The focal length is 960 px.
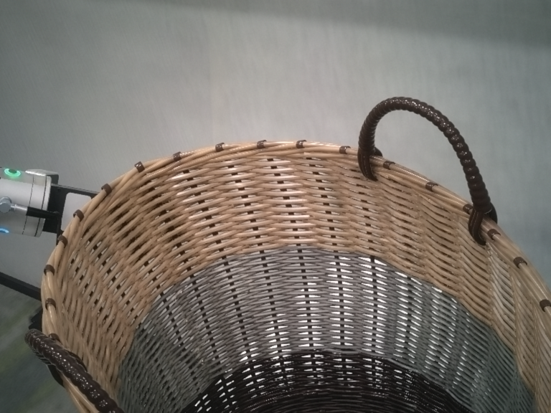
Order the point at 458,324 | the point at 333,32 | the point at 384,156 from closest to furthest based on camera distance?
the point at 458,324 → the point at 333,32 → the point at 384,156

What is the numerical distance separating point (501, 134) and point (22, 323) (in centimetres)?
144.5

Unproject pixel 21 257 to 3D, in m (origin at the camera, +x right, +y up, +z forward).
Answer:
(-0.583, -0.116, 2.197)

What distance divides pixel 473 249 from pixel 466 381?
160 millimetres

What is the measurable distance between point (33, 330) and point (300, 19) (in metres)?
0.69

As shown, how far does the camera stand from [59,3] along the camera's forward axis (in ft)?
4.84

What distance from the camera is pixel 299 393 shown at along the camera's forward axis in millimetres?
989

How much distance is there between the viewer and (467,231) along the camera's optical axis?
2.496ft

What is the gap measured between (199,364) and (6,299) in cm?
148.5

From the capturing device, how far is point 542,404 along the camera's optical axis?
2.326ft

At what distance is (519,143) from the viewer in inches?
42.74

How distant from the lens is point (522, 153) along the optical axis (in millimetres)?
1093

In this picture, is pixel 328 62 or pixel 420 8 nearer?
pixel 420 8

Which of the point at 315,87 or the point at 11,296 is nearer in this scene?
the point at 315,87

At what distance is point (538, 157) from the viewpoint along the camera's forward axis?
3.550 feet

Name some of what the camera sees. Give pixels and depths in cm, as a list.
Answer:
- clothes basket (69,348): 70.7 cm

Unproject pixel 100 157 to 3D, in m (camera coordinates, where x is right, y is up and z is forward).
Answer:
(-0.311, 0.087, 1.692)

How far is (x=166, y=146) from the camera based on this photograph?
1540 millimetres
